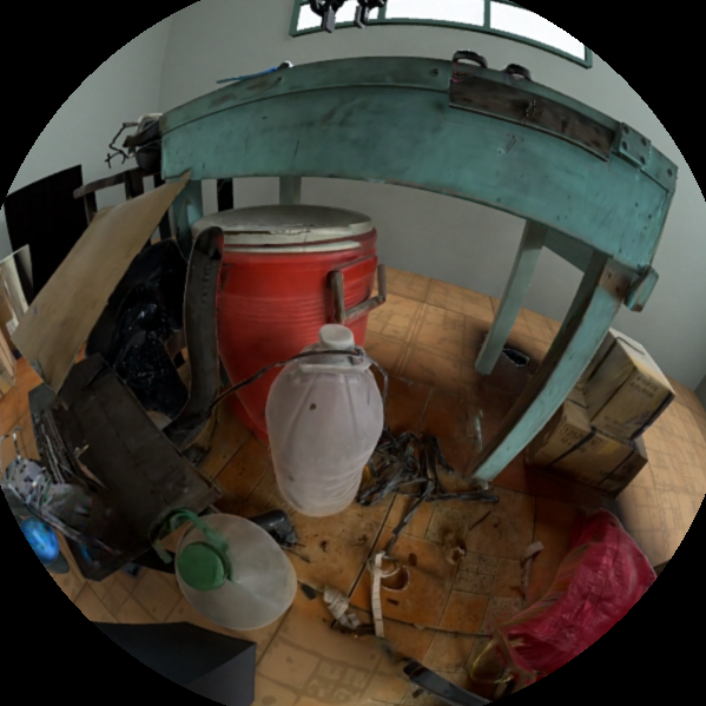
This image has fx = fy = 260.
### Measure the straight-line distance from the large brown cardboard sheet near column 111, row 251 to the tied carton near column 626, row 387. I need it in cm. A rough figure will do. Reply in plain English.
The distance from the large brown cardboard sheet near column 111, row 251 to the tied carton near column 626, row 387 is 105 centimetres.

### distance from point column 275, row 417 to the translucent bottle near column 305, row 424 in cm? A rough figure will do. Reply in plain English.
The 3D distance between point column 275, row 417 and the translucent bottle near column 305, row 424 comes to 4 centimetres.

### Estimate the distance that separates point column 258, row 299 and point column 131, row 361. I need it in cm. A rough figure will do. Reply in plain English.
The distance separating point column 258, row 299 and point column 131, row 361 is roughly 26 centimetres.

